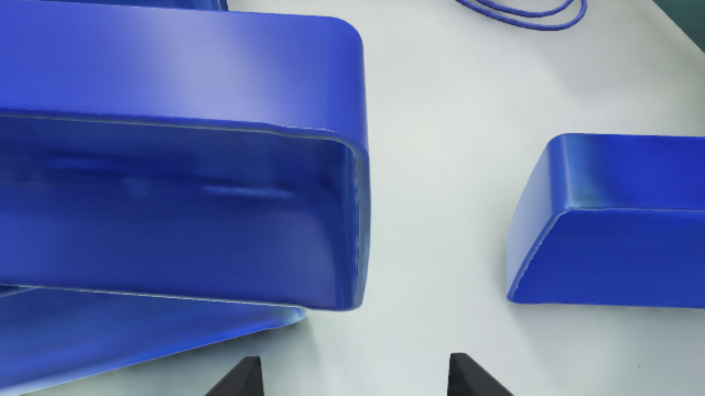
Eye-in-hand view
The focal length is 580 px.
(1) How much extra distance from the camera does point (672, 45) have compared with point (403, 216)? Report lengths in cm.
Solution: about 6.3 cm
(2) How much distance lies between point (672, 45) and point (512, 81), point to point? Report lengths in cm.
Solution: about 10.0 cm
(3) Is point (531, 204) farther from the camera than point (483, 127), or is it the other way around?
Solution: point (483, 127)
